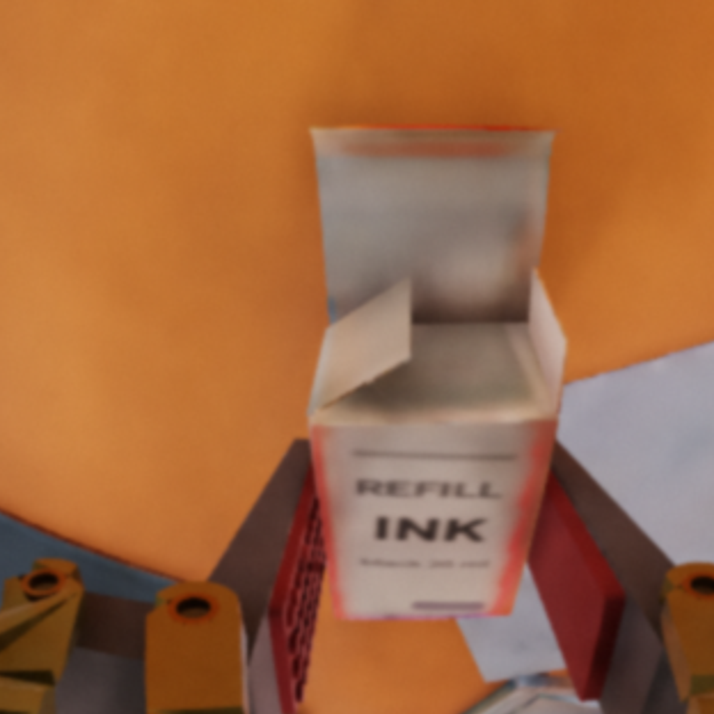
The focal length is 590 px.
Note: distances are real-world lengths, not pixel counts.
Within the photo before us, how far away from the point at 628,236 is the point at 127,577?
0.859 ft

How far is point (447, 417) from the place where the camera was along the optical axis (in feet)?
0.30

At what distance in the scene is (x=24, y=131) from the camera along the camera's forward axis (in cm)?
14.9

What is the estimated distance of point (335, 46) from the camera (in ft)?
0.44

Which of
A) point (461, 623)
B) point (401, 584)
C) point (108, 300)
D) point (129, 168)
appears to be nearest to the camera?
point (401, 584)

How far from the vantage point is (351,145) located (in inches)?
3.78

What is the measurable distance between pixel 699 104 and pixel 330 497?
140 millimetres

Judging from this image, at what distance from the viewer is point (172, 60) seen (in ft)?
0.45

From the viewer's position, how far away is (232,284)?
6.82 inches

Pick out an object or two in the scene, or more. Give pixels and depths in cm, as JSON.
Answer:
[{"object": "small ink box", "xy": [415, 484], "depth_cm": 10.0}]

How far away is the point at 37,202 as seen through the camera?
0.532 feet

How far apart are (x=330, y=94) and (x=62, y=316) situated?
0.12m

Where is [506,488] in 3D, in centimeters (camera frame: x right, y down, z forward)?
(2.6, 2.4, 10.0)

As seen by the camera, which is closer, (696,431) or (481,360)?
(481,360)

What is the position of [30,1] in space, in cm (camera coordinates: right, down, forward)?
(-9.5, -9.6, 12.7)

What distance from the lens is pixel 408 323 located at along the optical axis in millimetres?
94

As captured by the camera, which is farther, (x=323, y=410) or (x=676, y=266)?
(x=676, y=266)

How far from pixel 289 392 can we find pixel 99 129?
0.334 ft
